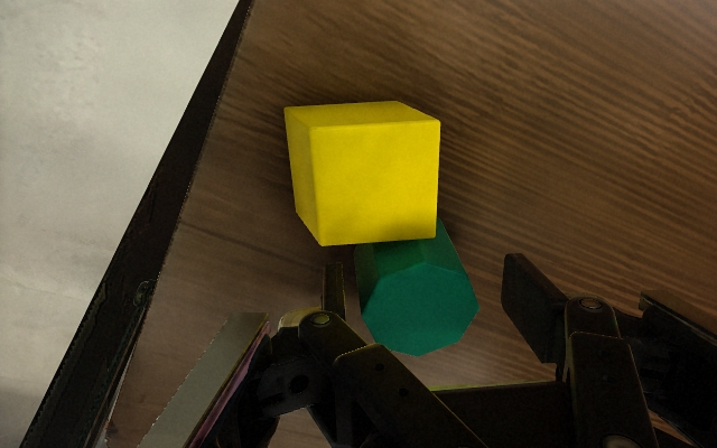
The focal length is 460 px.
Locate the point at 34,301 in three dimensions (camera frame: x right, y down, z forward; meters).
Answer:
(-0.713, 0.171, 1.021)

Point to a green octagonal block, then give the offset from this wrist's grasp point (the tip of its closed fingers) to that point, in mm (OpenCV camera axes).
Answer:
(426,290), offset (-1, 2, -24)

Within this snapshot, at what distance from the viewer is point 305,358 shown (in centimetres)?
11.7

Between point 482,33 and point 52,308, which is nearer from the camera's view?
point 482,33

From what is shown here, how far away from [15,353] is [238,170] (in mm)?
1232

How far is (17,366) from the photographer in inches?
43.48

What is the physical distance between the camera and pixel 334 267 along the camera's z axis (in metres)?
0.16

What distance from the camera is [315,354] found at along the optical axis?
0.11m

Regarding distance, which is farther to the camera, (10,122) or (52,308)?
(52,308)

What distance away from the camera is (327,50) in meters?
0.15

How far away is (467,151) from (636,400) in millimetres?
106

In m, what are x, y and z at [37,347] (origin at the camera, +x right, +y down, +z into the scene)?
(-0.747, 0.288, 1.082)

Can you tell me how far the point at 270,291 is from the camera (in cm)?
19.5

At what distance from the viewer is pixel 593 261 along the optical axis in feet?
0.66

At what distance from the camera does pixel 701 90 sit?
0.547 ft

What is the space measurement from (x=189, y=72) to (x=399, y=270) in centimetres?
79.0

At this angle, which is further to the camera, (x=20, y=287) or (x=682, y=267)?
(x=20, y=287)

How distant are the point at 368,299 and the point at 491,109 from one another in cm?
8.0
